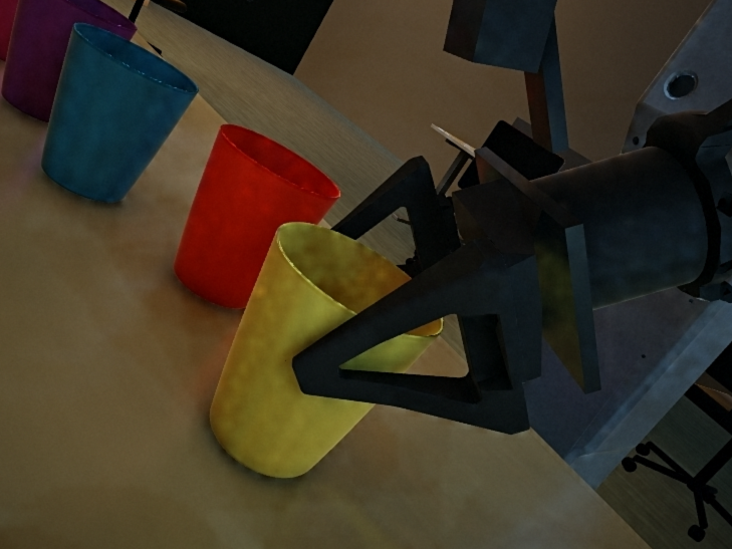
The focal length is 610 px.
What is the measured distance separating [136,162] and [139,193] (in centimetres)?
5.7

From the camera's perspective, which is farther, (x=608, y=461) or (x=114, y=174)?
(x=608, y=461)

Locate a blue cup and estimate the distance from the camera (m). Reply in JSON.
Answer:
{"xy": [105, 72], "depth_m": 0.332}

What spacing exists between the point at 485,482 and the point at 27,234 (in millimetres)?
278

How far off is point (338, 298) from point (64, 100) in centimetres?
20.4

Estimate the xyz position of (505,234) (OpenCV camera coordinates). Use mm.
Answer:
(45, -13, 198)

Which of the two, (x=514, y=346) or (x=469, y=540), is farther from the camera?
(x=469, y=540)

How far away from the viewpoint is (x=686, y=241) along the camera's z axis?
8.60 inches

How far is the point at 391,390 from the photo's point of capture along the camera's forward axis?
210 millimetres

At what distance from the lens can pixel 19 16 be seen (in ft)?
1.33

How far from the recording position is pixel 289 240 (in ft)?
0.84

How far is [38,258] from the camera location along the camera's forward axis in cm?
29.1

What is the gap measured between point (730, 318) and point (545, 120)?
1.881 feet

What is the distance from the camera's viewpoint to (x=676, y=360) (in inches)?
25.53

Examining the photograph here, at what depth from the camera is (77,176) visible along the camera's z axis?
1.184 ft

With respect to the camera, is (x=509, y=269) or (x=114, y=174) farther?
(x=114, y=174)

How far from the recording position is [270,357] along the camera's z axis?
0.22 meters

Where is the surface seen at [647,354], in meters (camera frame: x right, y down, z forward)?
(0.303, 0.087, 0.657)
